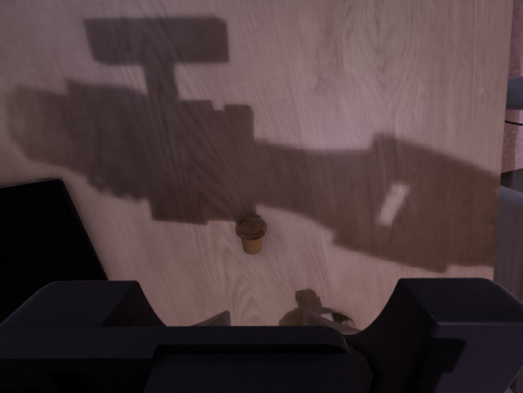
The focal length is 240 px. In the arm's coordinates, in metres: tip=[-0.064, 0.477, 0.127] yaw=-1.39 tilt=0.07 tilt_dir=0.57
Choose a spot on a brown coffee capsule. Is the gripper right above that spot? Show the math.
Brown coffee capsule: at (252, 227)
Where the gripper would land: (268, 230)
Gap right in the image ~ -0.016 m
Gap up in the image ~ 0.014 m
Image right, in the arm's axes = (cos(yaw), sin(yaw)) = (cos(-1.39), sin(-1.39)) = (0.180, -0.984)
Image up, in the arm's axes = (-sin(yaw), cos(yaw)) = (0.984, 0.180)
Move = gap right * image right + gap up * image up = -0.016 * (0.180, -0.984) + 0.014 * (0.984, 0.180) = (0.011, 0.018) m
Goal = tip + move = (-0.064, 0.477) + (0.011, 0.018) = (-0.053, 0.495) m
Length of the move = sqrt(0.011**2 + 0.018**2) = 0.021 m
Lined up (within 0.02 m)? 0.021 >= 0.02, so no
